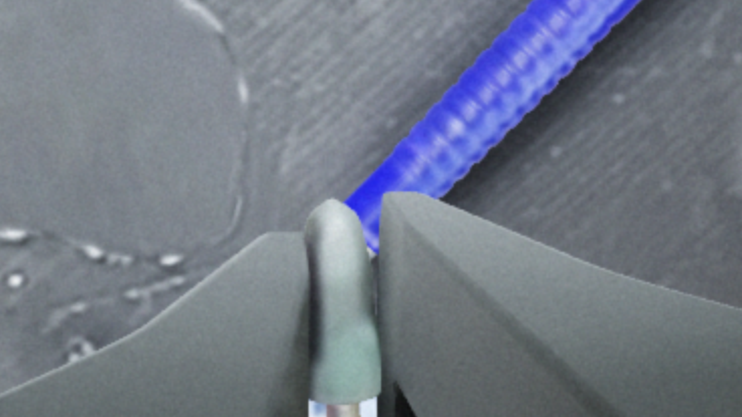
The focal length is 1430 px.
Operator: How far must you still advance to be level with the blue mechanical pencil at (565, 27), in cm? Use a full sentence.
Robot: The blue mechanical pencil at (565, 27) lies ahead of the gripper tips, along the gripper axis, by 5.0 centimeters.
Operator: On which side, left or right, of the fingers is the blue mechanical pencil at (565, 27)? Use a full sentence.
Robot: Aligning the TCP with the blue mechanical pencil at (565, 27) requires a shift to the right.
